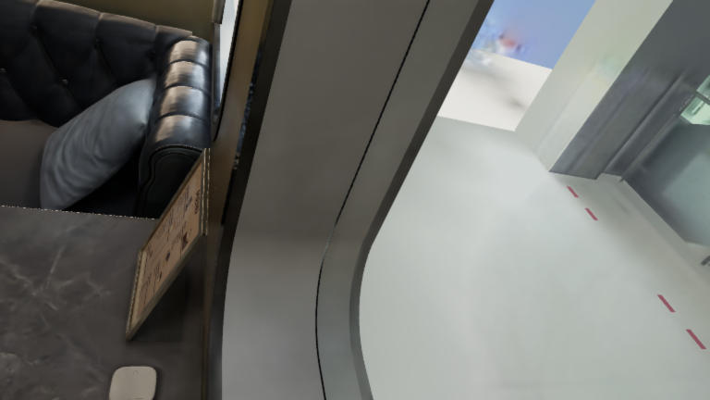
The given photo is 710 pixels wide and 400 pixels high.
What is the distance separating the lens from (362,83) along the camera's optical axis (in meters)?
0.62

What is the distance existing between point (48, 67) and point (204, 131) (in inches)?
27.51

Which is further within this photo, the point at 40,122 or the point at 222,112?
the point at 40,122

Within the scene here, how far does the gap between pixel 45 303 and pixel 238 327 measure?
14.48 inches

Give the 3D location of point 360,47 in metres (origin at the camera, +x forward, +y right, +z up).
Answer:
(0.583, 0.006, 0.189)

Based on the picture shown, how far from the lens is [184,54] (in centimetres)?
153.4

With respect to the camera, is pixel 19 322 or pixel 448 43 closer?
pixel 448 43

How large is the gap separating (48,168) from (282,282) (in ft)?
3.16

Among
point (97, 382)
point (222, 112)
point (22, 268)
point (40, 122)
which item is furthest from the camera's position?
point (40, 122)

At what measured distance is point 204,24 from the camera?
167.7cm

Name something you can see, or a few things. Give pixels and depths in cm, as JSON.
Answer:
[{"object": "menu stand", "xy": [149, 308], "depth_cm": 78.5}, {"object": "grey cushion", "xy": [109, 146], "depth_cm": 128.7}]

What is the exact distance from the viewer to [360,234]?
0.81 metres

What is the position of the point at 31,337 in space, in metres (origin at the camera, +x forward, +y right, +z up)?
(0.787, -0.540, -0.230)

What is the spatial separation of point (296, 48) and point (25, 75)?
4.539 ft

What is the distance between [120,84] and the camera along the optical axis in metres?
1.62

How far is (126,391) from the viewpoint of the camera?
76.2 cm

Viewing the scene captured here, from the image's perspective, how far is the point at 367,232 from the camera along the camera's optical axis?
815 mm

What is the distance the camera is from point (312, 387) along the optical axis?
74.7 centimetres
